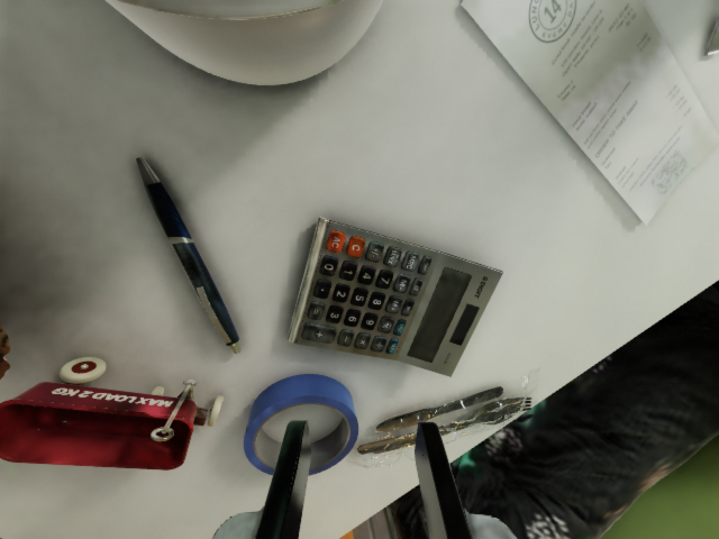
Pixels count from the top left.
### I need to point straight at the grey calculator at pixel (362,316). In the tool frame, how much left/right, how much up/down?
The alignment correction needed for the grey calculator at pixel (362,316) in the gripper frame is 0.1 cm to the right and 1.4 cm down.

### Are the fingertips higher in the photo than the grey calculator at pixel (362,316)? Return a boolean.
False.

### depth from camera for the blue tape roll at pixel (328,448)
The blue tape roll sits about 24.8 cm away.

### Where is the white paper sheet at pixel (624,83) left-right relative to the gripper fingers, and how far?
About 19.0 cm to the right.

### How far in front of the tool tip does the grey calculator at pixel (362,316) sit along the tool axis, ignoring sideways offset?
It's 10.4 cm.

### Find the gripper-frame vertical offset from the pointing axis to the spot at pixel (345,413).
For the arm to point straight at the spot at pixel (345,413), its up/down shift in the gripper's own frame is 9.9 cm down.

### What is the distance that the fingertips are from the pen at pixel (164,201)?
I estimate 16.3 cm.

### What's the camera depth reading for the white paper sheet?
It's about 19.2 cm away.

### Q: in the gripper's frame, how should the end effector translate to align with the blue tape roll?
You'd go 3.0 cm to the left and 15.2 cm down.

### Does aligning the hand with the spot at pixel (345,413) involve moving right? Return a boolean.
False

